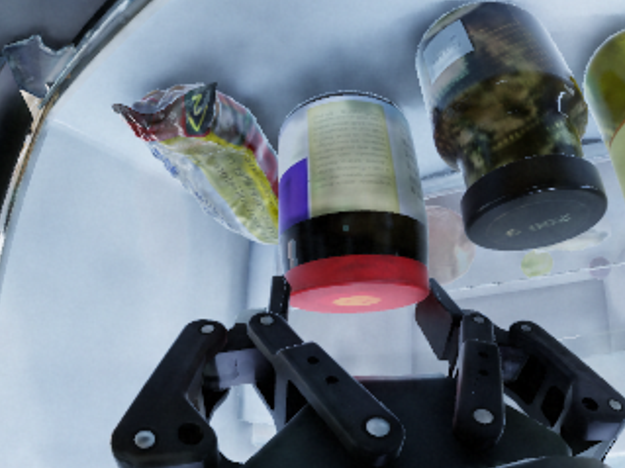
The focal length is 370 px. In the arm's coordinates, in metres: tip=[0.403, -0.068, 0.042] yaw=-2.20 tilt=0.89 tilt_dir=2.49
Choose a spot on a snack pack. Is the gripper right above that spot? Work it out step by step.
Snack pack: at (234, 167)
Spot straight below the gripper: (351, 285)
Gap right in the image ≈ -0.061 m
Gap up in the image ≈ -0.006 m (measured parallel to the ground, though from here the point appears above the landing spot)
Image right, in the arm's axes = (cos(yaw), sin(yaw)) = (cos(-2.20), sin(-2.20)) = (-0.589, -0.808)
Image up, in the arm's axes = (-sin(yaw), cos(yaw)) = (0.808, -0.589)
Move = gap right × image right + gap up × image up = -0.061 × (-0.589, -0.808) + (-0.006) × (0.808, -0.589) = (0.031, 0.053) m
Goal = tip + move = (0.403, -0.068) + (0.031, 0.053) = (0.434, -0.015) m
Length of the move = √(0.031² + 0.053²) = 0.061 m
Lined up (within 0.02 m)? 0.061 ≥ 0.02, so no
